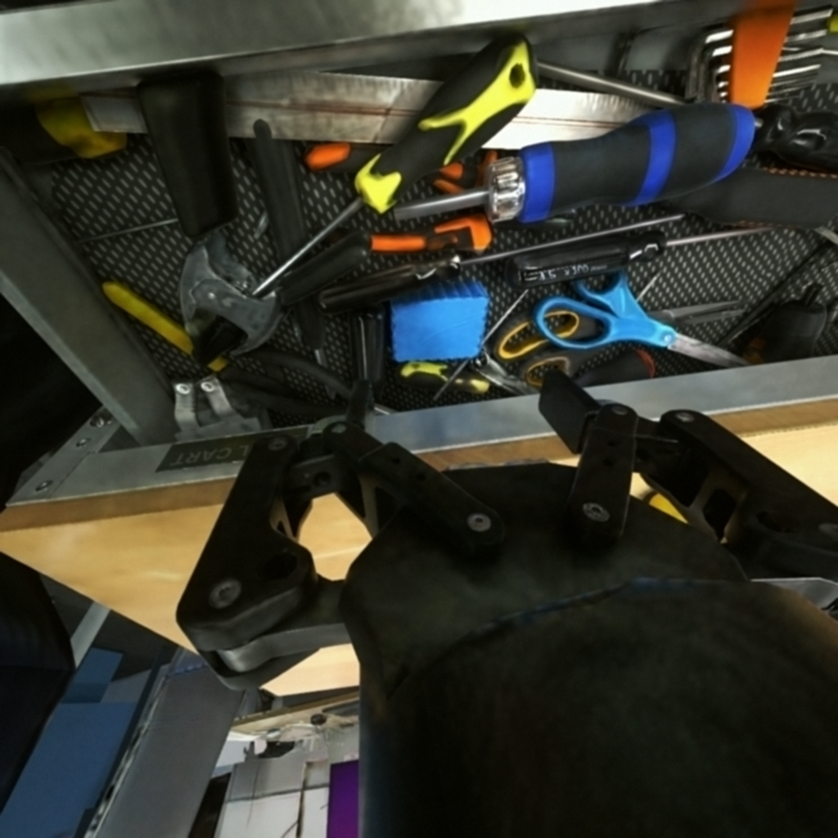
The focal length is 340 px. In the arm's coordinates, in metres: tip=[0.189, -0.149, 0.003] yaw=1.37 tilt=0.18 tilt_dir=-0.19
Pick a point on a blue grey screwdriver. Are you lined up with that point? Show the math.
Blue grey screwdriver: pixel (700, 137)
Spot straight below the gripper: (435, 320)
Error right in the image ≈ 0.124 m
Error up in the image ≈ 0.092 m
Image right, in the arm's axes = (cos(yaw), sin(yaw)) = (cos(1.37), sin(1.37)) = (0.199, 0.980)
Image up, in the arm's axes = (-sin(yaw), cos(yaw)) = (-0.980, 0.199)
Move = error right × image right + error up × image up = 0.124 × (0.199, 0.980) + 0.092 × (-0.980, 0.199) = (-0.065, 0.140) m
New position = tip + move = (0.189, -0.149) + (-0.065, 0.140) = (0.124, -0.009) m
Length of the move = √((-0.065)² + 0.140²) = 0.154 m
Lined up (within 0.02 m)? 0.154 ≥ 0.02, so no
